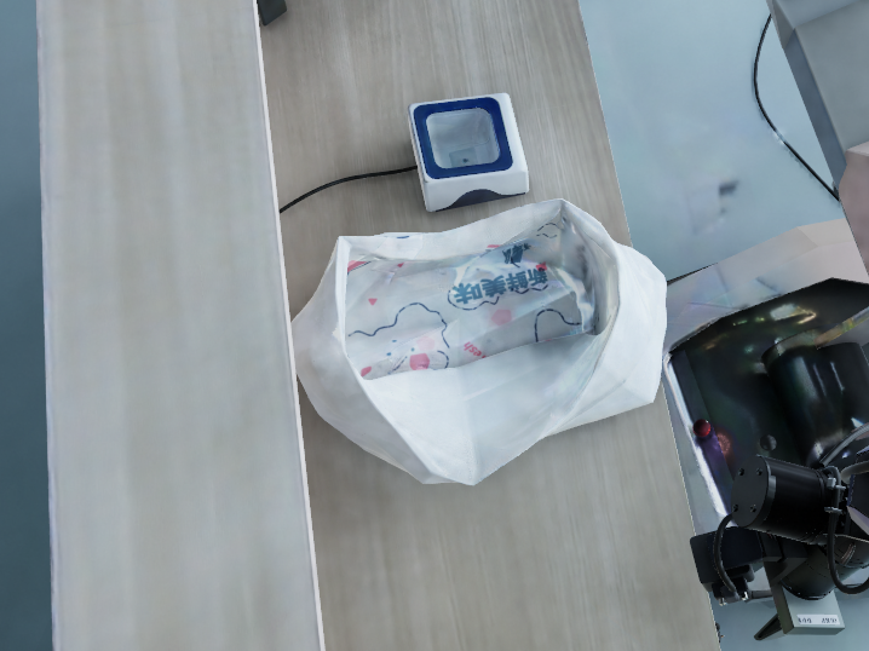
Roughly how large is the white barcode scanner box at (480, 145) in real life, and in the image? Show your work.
Real size ≈ 11.0 cm
Endpoints: (415, 159), (520, 138)
Size in the image = √((520 - 415)² + (159 - 138)²) = 107 px
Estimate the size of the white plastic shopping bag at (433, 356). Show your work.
Real size ≈ 35.5 cm
Endpoints: (300, 379), (666, 316)
Size in the image = √((666 - 300)² + (379 - 316)²) = 371 px
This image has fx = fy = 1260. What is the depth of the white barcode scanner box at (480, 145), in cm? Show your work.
Depth = focal length · real size / size in the image = 1260 · 11.0 / 107 = 129.5 cm
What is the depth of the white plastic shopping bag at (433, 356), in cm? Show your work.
Depth = focal length · real size / size in the image = 1260 · 35.5 / 371 = 120.6 cm
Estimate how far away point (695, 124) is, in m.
2.154
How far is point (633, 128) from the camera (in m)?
2.160
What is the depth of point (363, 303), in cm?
128.1
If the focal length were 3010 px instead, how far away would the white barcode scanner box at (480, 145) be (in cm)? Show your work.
Depth = focal length · real size / size in the image = 3010 · 11.0 / 107 = 309.4 cm
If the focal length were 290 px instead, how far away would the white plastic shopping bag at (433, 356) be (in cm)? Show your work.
Depth = focal length · real size / size in the image = 290 · 35.5 / 371 = 27.7 cm
